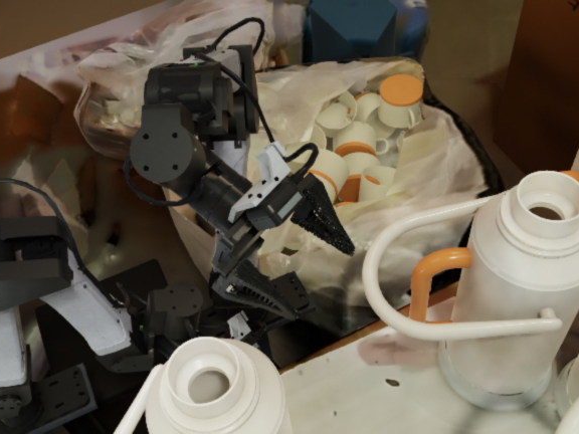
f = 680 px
**Question:** Say how far the point at (353, 117) is from the thermos shell at (577, 417). I need it in metres.
**Answer:** 1.10

**Question:** What's the depth of the point at (413, 90) in this frame? I need it in metres.
**Answer:** 1.53

**Question:** Which is nearer in depth, the point at (52, 248) or the thermos shell at (577, 417)?
**Answer:** thermos shell at (577, 417)

